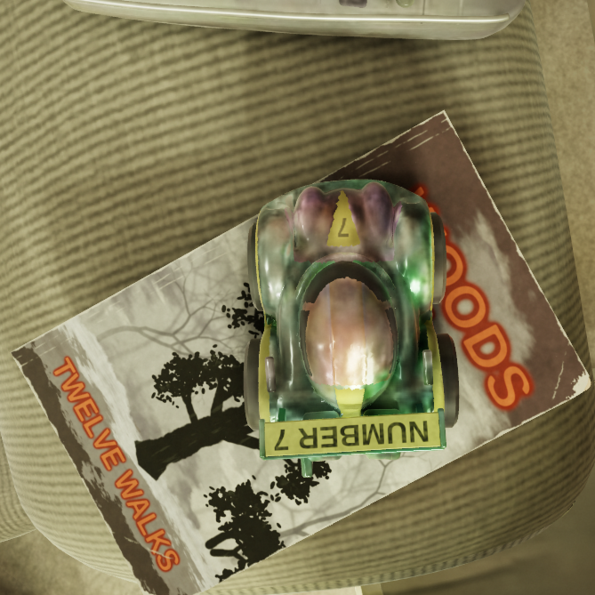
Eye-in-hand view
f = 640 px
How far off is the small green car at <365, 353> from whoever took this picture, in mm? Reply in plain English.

I'd say 167 millimeters.

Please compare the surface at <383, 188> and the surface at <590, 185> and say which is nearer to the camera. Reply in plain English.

The surface at <383, 188> is closer to the camera.

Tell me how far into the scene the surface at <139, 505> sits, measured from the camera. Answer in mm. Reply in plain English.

It's roughly 224 millimeters from the lens.

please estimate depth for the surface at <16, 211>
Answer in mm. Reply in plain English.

280 millimeters from the camera.

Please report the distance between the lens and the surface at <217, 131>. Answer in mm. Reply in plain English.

244 millimeters or so.

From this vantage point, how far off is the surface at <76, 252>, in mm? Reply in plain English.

That's 268 millimeters.

